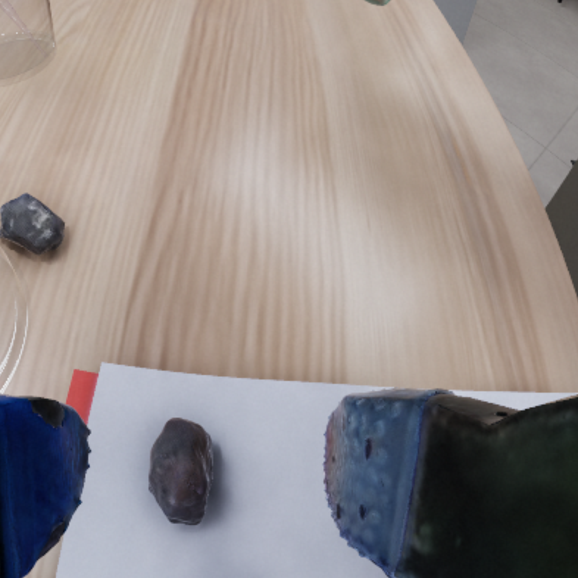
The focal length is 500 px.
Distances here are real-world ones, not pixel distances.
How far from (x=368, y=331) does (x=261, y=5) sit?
26.2 cm

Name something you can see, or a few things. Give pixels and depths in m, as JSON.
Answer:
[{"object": "dark grey mineral", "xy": [21, 225], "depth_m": 0.171}]

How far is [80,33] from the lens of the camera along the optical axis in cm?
27.6

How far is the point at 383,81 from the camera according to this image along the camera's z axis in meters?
0.281

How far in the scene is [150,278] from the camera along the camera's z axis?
0.183 meters

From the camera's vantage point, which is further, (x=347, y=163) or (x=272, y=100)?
(x=272, y=100)

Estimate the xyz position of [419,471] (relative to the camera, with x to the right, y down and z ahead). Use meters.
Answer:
(0.019, 0.026, 0.067)

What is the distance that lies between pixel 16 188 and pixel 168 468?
0.149 metres

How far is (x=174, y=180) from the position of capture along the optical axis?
212mm

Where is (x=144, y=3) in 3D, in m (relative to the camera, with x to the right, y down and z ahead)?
(-0.096, -0.207, 0.306)

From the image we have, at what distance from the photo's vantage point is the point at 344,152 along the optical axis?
9.37 inches

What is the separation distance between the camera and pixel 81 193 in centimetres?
20.1

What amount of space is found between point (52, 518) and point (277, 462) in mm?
92

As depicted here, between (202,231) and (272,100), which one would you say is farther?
(272,100)

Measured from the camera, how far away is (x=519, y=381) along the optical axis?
0.183 meters

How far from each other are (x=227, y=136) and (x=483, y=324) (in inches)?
5.74

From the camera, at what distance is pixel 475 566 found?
5.5 centimetres

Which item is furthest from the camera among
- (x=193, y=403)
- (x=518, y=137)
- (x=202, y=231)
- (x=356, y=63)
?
(x=518, y=137)
